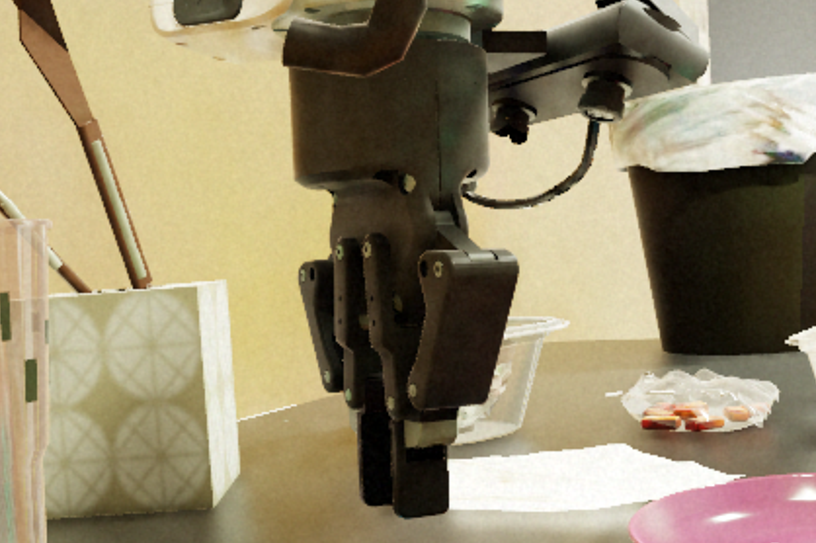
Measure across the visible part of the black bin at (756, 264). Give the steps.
Physical size ≈ 28.1 cm
Opposite edges: (745, 80), (779, 353)
Size in pixels = √((779 - 745)² + (353 - 80)²) = 275 px
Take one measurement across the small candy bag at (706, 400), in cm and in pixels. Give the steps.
Physical size ≈ 10.5 cm
Opposite edges: (621, 400), (773, 400)
Size in pixels = 773 - 621 = 152 px
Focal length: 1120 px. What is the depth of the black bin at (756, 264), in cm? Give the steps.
Distance from the camera = focal length · physical size / size in pixels = 1120 · 28.1 / 275 = 114.4 cm
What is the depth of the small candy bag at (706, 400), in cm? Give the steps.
Distance from the camera = focal length · physical size / size in pixels = 1120 · 10.5 / 152 = 77.4 cm
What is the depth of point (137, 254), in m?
0.684
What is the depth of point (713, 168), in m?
1.132
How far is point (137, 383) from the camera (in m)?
0.650
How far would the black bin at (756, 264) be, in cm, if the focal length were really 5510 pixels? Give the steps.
Distance from the camera = focal length · physical size / size in pixels = 5510 · 28.1 / 275 = 563.0 cm
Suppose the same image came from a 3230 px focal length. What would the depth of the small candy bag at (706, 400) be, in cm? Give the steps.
Distance from the camera = focal length · physical size / size in pixels = 3230 · 10.5 / 152 = 223.1 cm
